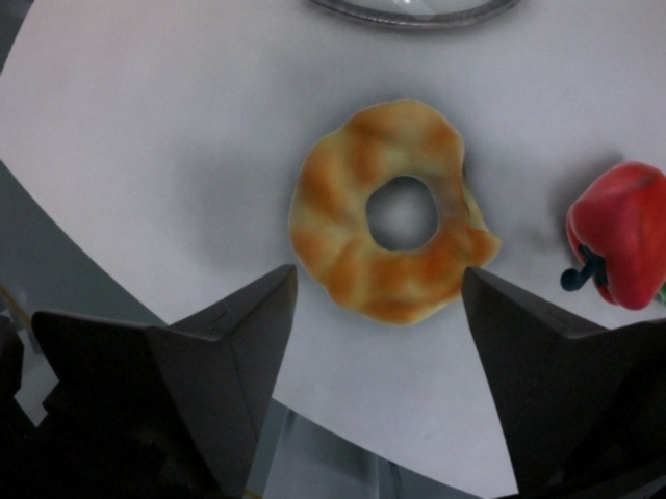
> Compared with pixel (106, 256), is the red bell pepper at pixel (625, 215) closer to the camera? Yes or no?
yes
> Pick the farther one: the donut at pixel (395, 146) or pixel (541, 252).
pixel (541, 252)
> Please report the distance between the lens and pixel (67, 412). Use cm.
about 3.8cm
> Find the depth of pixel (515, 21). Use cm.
about 13.1cm
